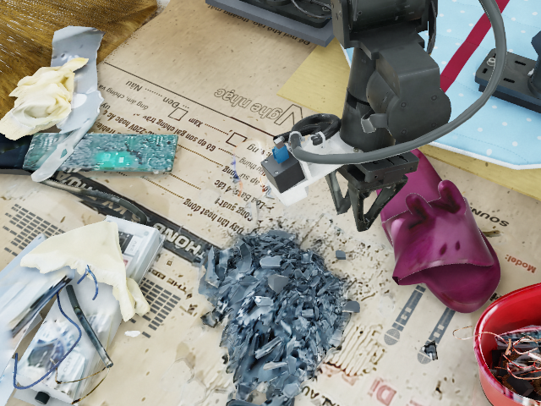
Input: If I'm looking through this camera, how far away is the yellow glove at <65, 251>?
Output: ~80.2 centimeters
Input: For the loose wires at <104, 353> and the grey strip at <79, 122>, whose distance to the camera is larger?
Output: the grey strip
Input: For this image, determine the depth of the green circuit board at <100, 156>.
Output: ~97.2 centimeters
